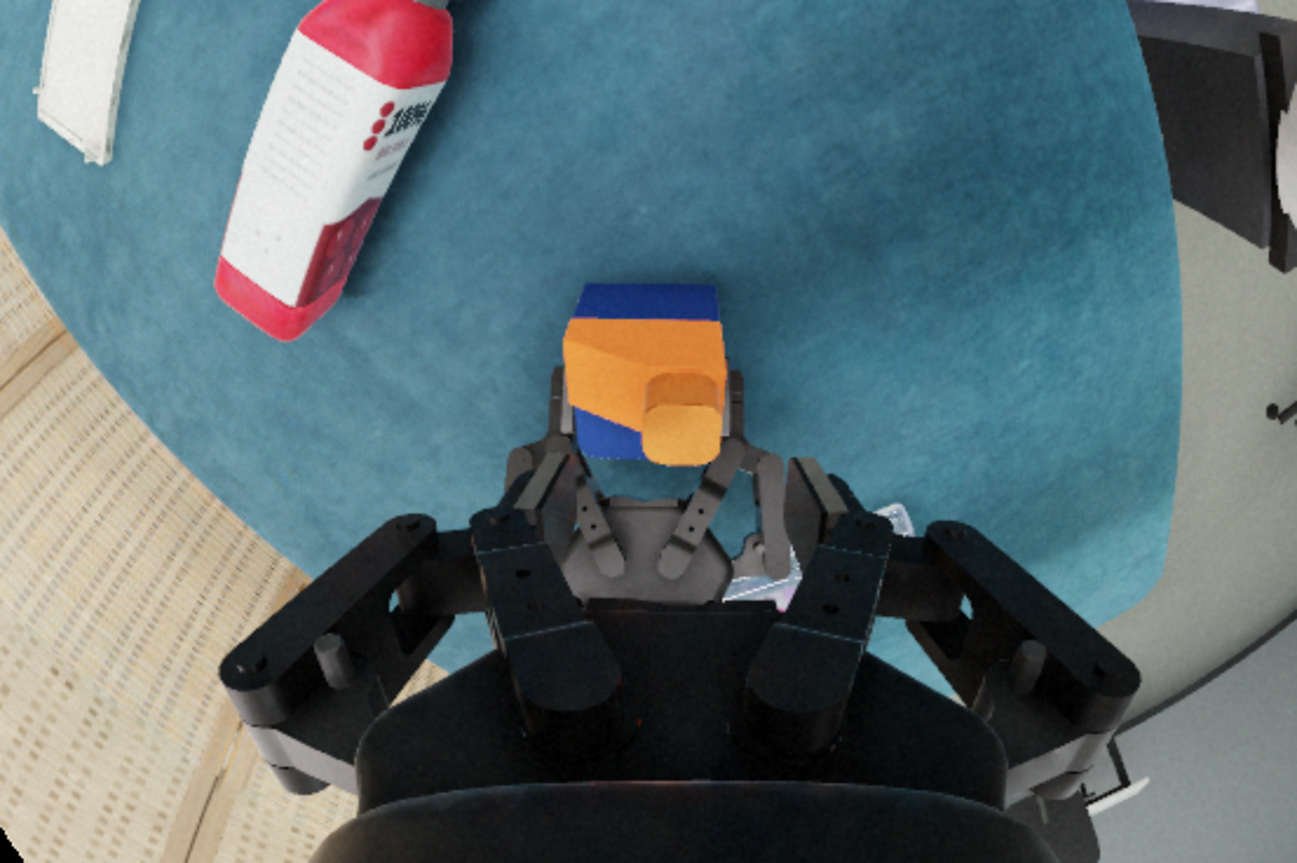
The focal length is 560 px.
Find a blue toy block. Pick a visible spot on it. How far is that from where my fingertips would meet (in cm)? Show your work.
Where the fingertips would meet: at (681, 491), depth ~ 15.4 cm
Blue toy block: at (615, 296), depth ~ 25.3 cm
Ahead = object depth - fingertip depth = 25.3 - 15.4 = 9.9 cm
Right of the fingertips ~ -3.1 cm
Down from the fingertips ~ -7.0 cm
Straight-line distance = sqrt(ahead**2 + right**2 + down**2) = sqrt(9.9**2 + (-3.1)**2 + (-7.0)**2) = 12.5 cm
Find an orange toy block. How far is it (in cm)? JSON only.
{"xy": [683, 413], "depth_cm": 19.1}
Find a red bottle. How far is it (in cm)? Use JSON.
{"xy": [369, 116], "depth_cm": 16.4}
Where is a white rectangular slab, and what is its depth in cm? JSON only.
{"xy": [102, 151], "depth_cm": 18.6}
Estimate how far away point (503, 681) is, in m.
0.066
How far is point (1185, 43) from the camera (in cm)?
22.5
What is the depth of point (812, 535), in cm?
12.4
